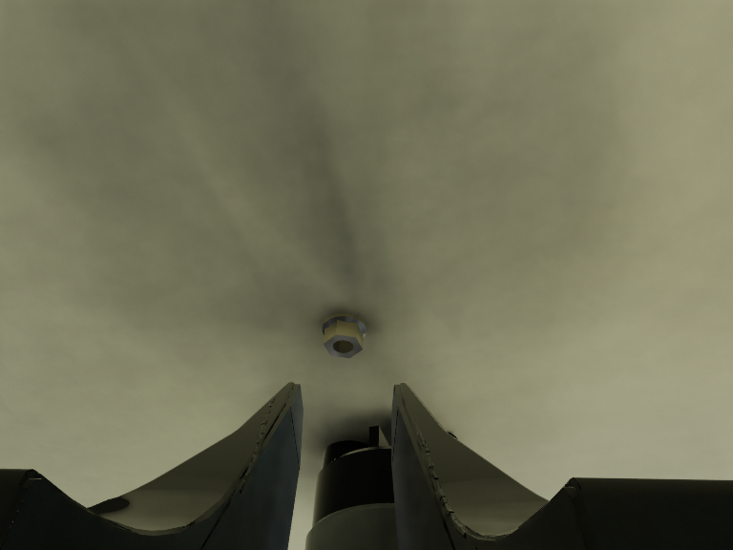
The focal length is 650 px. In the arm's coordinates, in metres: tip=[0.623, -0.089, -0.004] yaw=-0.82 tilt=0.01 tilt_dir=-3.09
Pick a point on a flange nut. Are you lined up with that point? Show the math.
Flange nut: pixel (351, 330)
Going straight down, the gripper lands at: (349, 299)
Offset right in the image ≈ 0.000 m
Offset up in the image ≈ -0.007 m
Image right, in the arm's axes = (cos(yaw), sin(yaw)) = (cos(-0.82), sin(-0.82)) = (0.682, -0.731)
Image up, in the arm's axes = (-sin(yaw), cos(yaw)) = (0.731, 0.682)
Move = offset right × image right + offset up × image up = 0.000 × (0.682, -0.731) + (-0.007) × (0.731, 0.682) = (-0.005, -0.005) m
Target = tip + move = (0.623, -0.089) + (-0.005, -0.005) = (0.618, -0.094) m
Distance to move = √((-0.005)² + (-0.005)²) = 0.007 m
Lined up (within 0.02 m)? 0.007 < 0.02, so yes
